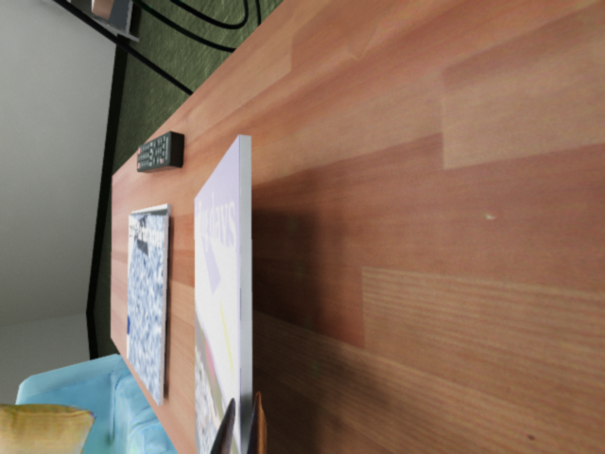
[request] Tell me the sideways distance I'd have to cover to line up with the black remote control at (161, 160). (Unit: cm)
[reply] Left by 12.9 centimetres.
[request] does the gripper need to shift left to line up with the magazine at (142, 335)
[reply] Yes.
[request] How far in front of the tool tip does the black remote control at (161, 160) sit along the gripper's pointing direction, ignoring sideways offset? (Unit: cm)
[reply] 23.1 centimetres.
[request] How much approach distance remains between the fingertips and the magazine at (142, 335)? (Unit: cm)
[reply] 31.1 centimetres.
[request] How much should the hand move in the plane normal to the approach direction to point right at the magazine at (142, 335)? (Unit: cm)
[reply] Left by 19.5 centimetres; down by 10.7 centimetres.
